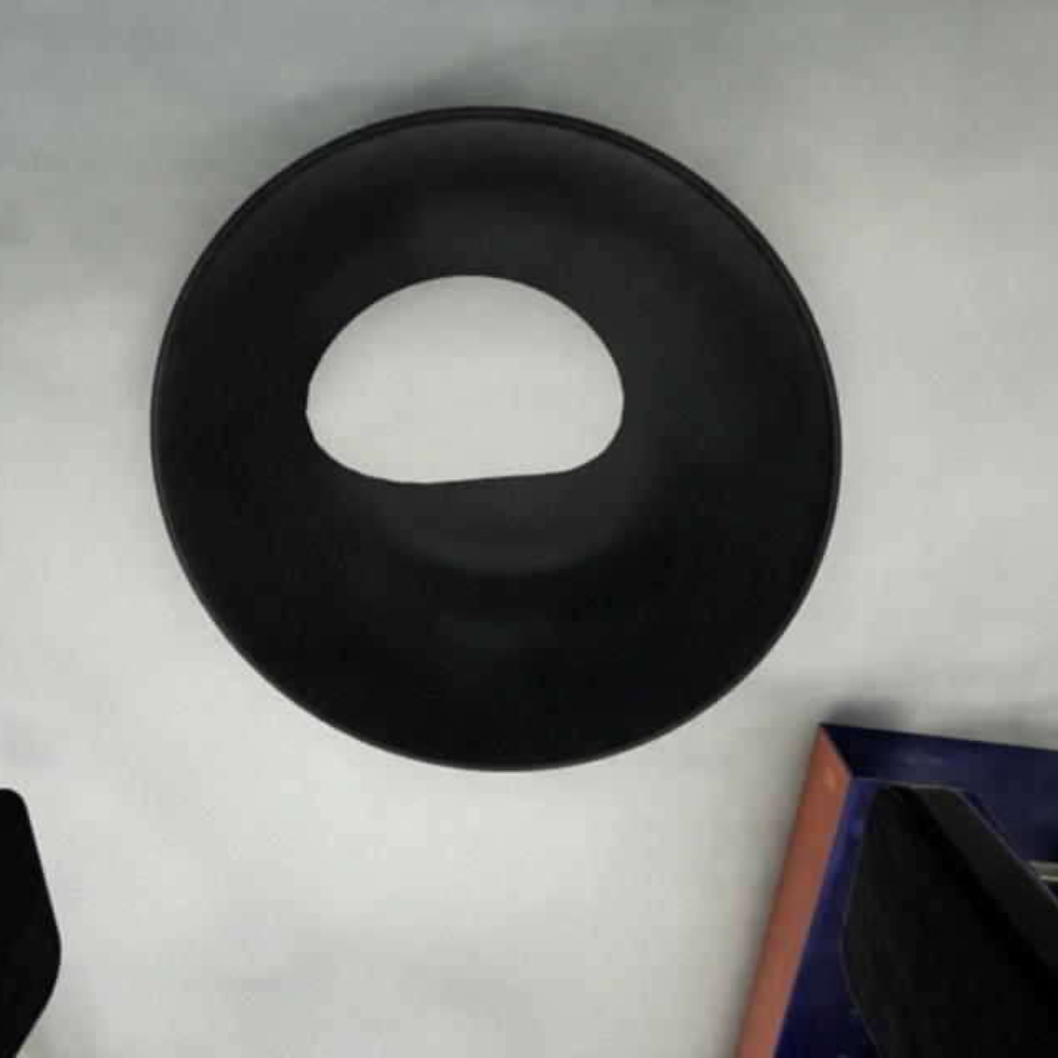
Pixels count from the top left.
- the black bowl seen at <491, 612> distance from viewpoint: 26.3 cm
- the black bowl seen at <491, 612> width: 17.3 cm
